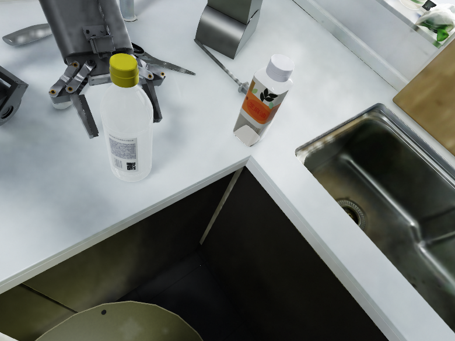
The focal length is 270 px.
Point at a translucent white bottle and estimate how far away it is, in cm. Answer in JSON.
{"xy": [122, 141], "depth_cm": 35.7}
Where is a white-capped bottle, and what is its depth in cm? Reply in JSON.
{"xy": [263, 94], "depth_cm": 45.3}
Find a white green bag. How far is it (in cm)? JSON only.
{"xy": [436, 21], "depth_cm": 71.2}
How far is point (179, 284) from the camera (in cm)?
117.3
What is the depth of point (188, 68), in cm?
63.9
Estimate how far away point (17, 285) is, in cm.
43.1
